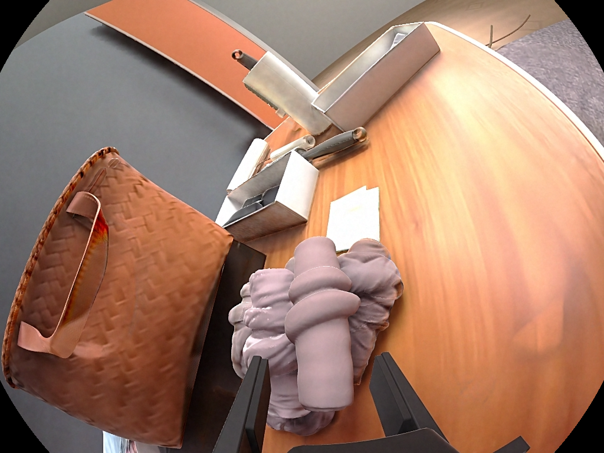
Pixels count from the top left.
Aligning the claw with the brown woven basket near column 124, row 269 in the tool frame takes 157 mm to the left and 29 mm up.
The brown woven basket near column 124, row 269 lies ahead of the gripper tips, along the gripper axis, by 61 mm.
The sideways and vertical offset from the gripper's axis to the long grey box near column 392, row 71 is 120 mm to the right and 271 mm up.
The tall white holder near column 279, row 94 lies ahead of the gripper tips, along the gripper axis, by 277 mm.
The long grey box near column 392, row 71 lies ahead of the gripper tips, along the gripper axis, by 203 mm.
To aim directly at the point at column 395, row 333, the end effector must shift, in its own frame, down.
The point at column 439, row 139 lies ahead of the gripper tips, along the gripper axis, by 118 mm.
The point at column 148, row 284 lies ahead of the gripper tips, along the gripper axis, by 69 mm.
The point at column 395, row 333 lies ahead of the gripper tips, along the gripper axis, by 55 mm.
